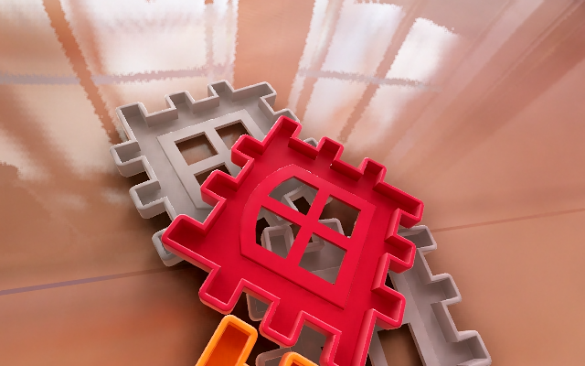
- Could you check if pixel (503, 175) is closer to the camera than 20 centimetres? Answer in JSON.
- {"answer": true}
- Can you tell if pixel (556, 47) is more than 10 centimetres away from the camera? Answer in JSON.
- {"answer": true}
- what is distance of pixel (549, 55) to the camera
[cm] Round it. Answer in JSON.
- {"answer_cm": 18}
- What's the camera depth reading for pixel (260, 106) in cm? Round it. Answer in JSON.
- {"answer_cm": 10}
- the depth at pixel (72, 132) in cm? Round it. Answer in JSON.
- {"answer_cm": 8}
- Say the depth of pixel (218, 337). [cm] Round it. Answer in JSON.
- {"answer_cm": 5}
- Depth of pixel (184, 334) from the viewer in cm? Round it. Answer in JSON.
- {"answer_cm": 6}
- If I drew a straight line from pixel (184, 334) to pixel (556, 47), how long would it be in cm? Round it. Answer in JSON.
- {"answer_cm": 27}
